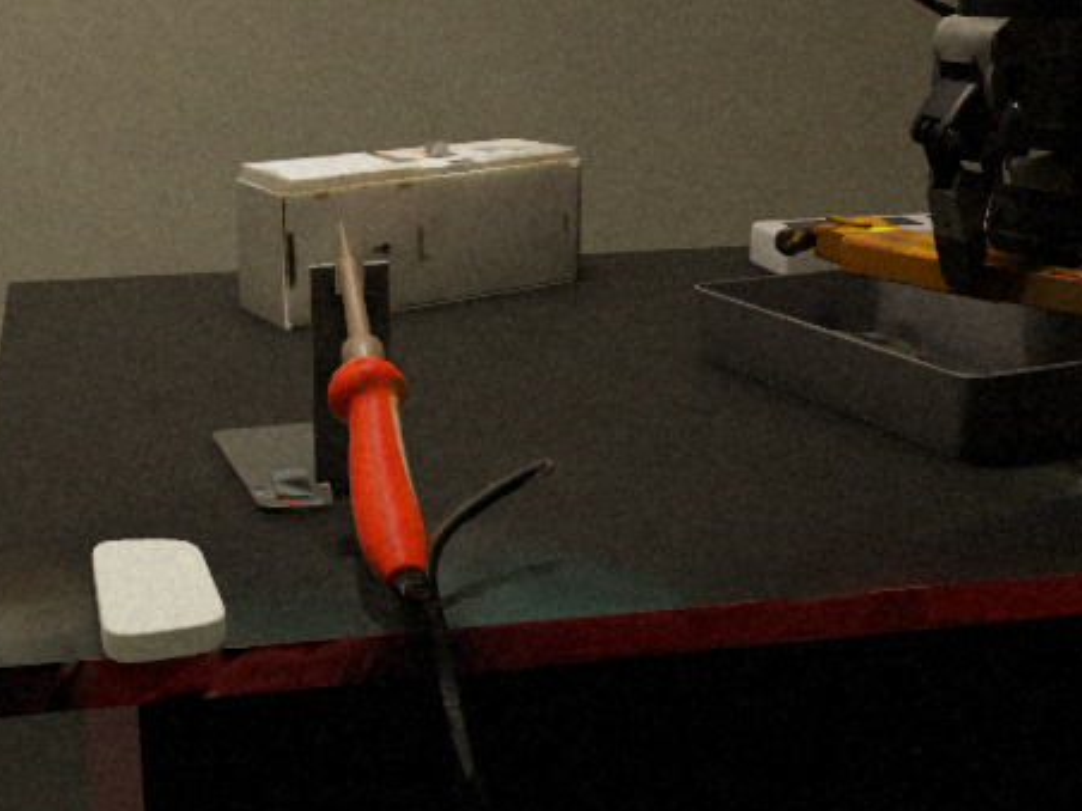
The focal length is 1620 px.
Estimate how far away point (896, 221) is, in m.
1.097
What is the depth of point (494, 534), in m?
0.623
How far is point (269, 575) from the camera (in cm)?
58.6
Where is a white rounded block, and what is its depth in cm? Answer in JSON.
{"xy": [161, 582], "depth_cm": 55.2}
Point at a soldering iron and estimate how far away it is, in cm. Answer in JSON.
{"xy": [353, 391], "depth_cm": 59.3}
